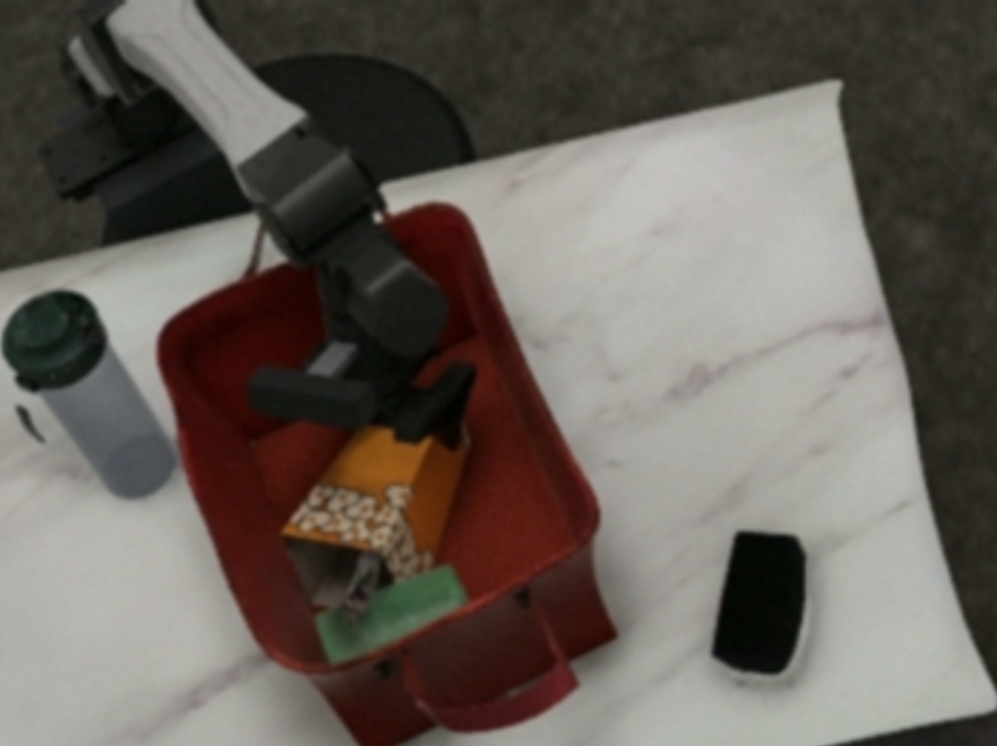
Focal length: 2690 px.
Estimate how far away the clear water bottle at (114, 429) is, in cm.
212.0
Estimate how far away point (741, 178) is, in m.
2.225
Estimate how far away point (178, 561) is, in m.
2.148
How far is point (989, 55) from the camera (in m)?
3.182
